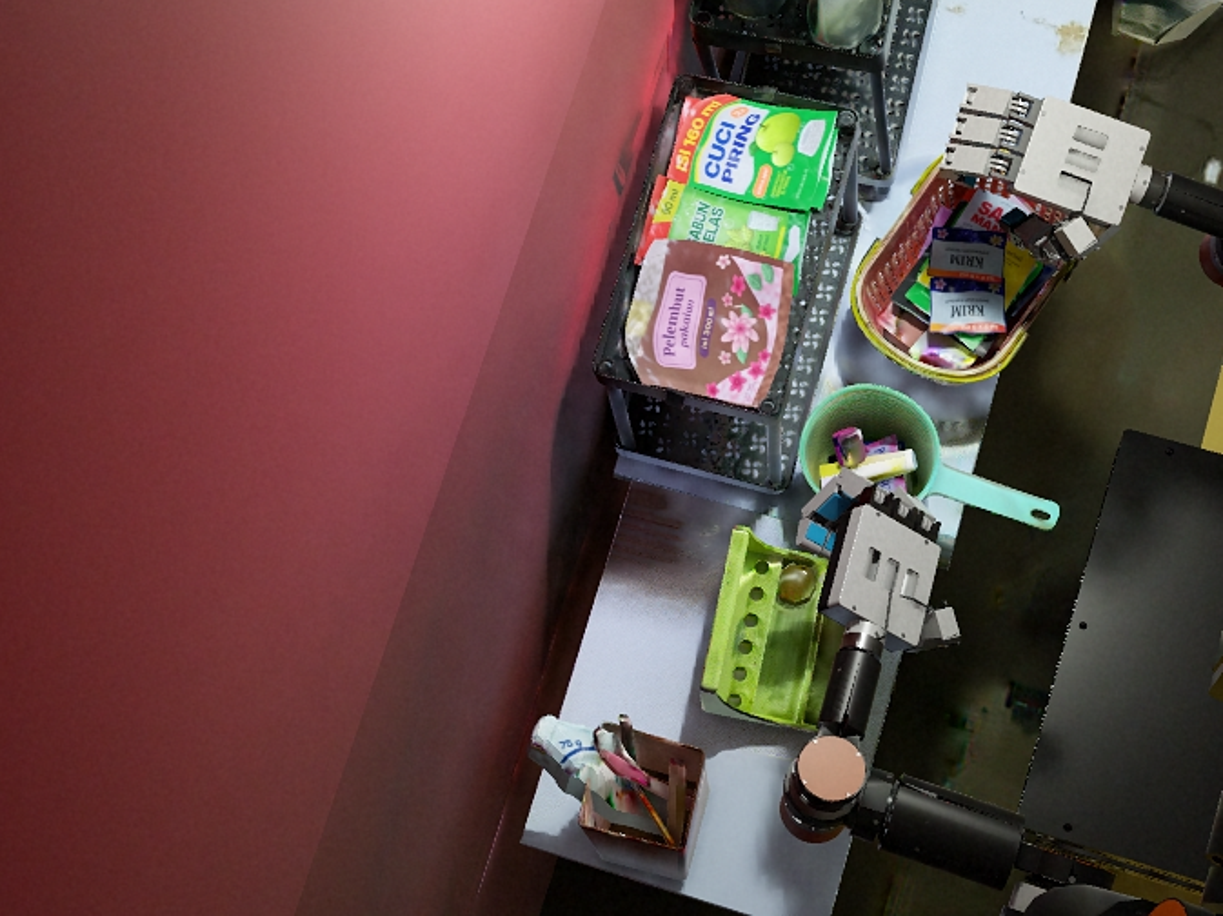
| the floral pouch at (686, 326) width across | 16 centimetres |
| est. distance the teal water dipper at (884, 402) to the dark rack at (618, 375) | 33 centimetres |
